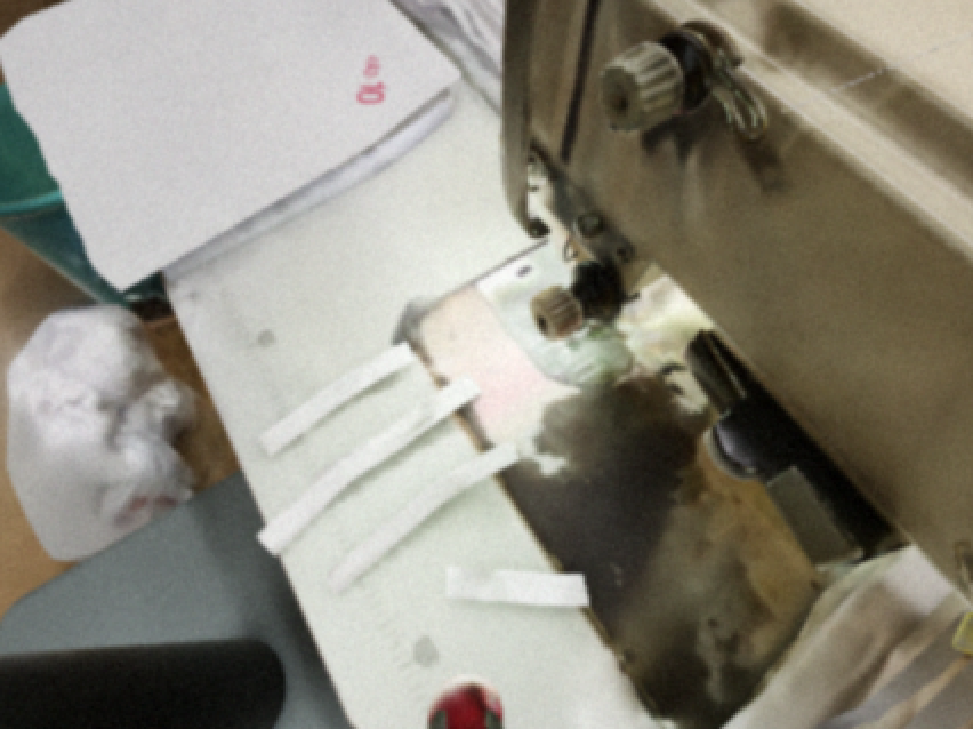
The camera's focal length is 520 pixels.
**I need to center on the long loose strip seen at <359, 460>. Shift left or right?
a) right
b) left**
b

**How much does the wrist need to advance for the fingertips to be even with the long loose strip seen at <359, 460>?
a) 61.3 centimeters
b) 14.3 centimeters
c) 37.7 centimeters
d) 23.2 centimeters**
b

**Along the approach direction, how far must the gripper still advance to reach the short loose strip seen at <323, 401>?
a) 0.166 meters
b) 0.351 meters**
a

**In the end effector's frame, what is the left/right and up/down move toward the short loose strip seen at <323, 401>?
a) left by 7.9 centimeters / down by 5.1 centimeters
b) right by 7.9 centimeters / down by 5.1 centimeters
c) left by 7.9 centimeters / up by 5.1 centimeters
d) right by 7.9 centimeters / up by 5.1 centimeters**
c

